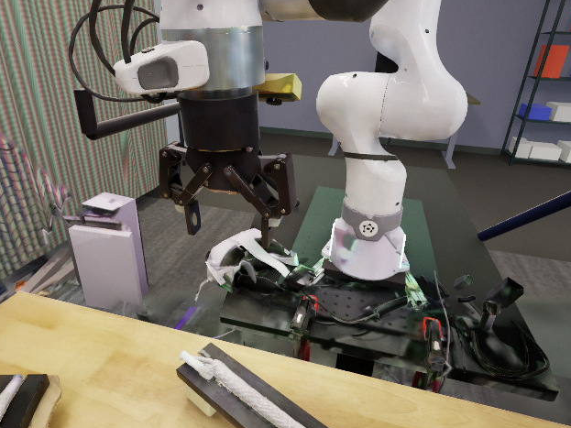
Input: Looking at this photo, is the white strapped gear at pixel (248, 247) farther from the camera than point (413, 126)? Format: JSON
Output: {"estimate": true}
Input: If I'm looking through this camera, how far away is point (253, 174)? (Unit: millimetres) Format: JSON
Output: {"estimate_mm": 350}
Input: Which one is less deep in the scene, the straight black board at pixel (216, 391) or point (93, 36)? Format: JSON
Output: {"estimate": "point (93, 36)"}
Input: Calculate the distance from the straight black board at pixel (216, 391) to the white strapped gear at pixel (248, 247). (Unit: millimetres) Format: JSON
Output: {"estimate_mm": 308}
Input: Depth estimate for point (59, 308), please. (Unit: millimetres) Format: JSON
Output: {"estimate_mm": 688}
Input: From where the camera stands, is point (281, 209) or the white rope at pixel (254, 400) closer? Format: JSON
Output: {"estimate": "point (281, 209)"}
Input: From where this photo was taken, how far away is point (409, 206)? (Unit: millimetres) Format: JSON
Output: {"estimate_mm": 1124}
Input: At what distance from the camera does point (255, 102) appear? (Unit: millimetres) Format: JSON
Output: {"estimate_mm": 323}
